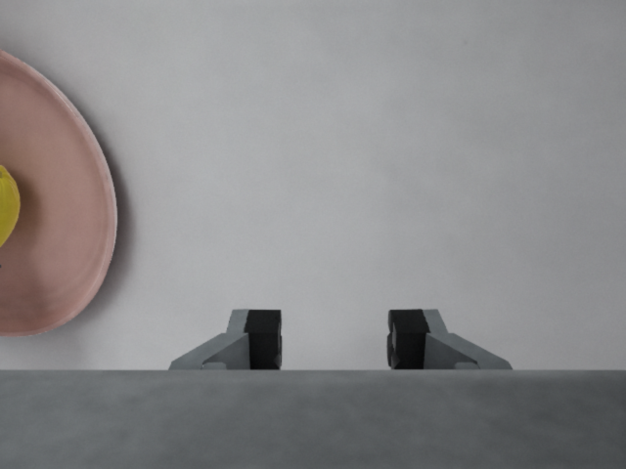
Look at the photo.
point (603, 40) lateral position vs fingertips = right by 5.4 inches
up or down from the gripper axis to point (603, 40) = up
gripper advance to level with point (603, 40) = 5.7 inches
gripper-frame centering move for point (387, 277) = right by 1.5 inches, down by 2.2 inches
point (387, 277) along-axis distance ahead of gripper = 6.5 inches
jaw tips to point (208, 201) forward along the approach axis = 7.4 inches
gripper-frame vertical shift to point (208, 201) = down by 0.6 inches
